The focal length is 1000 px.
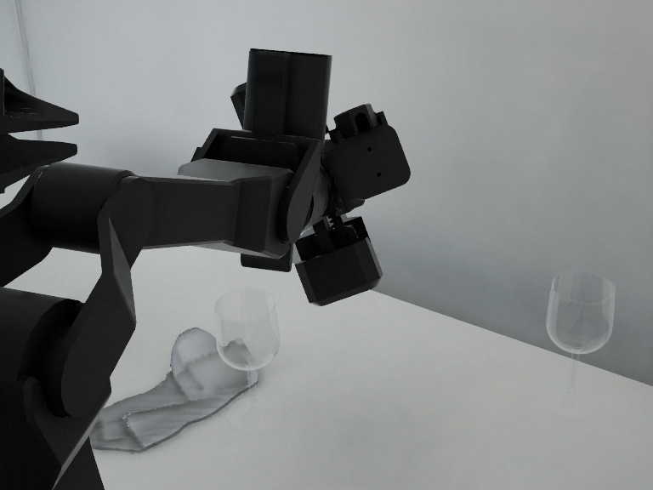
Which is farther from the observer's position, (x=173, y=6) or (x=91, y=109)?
(x=91, y=109)

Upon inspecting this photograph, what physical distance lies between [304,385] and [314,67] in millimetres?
400

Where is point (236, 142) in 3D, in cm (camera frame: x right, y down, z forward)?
(-5.9, -6.7, 65.4)

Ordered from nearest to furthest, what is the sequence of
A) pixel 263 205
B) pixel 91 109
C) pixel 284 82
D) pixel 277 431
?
pixel 263 205, pixel 284 82, pixel 277 431, pixel 91 109

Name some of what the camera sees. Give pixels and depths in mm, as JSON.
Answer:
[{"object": "clear wine glass", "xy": [576, 291], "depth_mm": 905}]

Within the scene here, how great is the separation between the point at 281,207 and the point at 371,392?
0.392m

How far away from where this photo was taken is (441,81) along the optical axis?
1.161 m

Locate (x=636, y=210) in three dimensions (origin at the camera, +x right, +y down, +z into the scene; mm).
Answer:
(339, -38, 1094)

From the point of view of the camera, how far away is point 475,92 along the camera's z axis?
1142mm

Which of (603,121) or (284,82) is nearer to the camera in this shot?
(284,82)

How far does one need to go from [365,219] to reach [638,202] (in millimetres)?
374

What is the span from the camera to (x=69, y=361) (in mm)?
381

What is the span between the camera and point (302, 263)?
0.790 meters

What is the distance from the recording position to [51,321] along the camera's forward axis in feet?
1.271

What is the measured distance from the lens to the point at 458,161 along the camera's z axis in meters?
1.198

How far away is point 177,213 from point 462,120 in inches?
28.25

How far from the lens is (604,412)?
3.027ft

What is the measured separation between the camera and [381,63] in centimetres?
119.8
